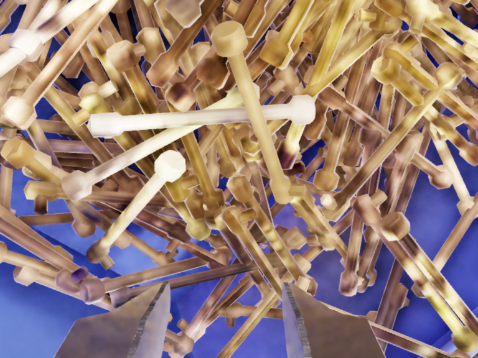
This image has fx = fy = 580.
The gap between the jaw tips and the knobbed rod at (76, 191) is about 10 centimeters.
Measured at the fingertips, my distance to the brown knobbed rod at (224, 41) is 8 centimeters.
Straight-line range from the fingertips to pixel (254, 322): 14 centimeters.
Straight-line range from the fingertips to pixel (404, 178): 16 centimeters.
The Euclidean distance from the gripper fingertips to pixel (239, 258) is 13 centimeters.
